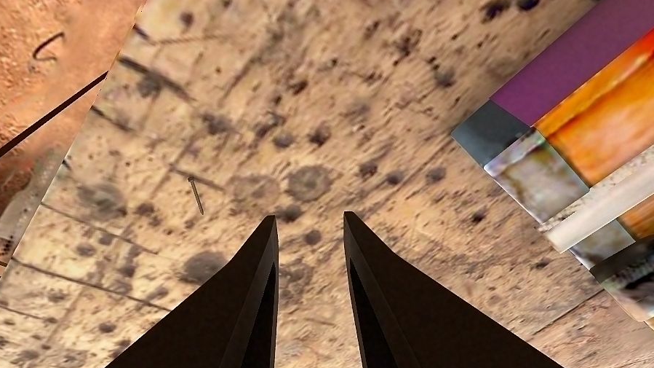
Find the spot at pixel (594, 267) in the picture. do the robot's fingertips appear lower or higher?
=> higher
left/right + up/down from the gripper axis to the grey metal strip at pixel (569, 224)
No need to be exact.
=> 11 cm to the right / 2 cm down
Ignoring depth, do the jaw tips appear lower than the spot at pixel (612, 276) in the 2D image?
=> no
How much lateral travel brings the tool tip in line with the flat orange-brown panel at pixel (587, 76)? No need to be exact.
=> 10 cm to the right
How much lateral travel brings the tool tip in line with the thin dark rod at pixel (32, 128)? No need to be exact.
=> 28 cm to the left
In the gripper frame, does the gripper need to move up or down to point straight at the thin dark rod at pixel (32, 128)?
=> down
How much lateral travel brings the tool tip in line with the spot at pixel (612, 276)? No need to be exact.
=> 14 cm to the right
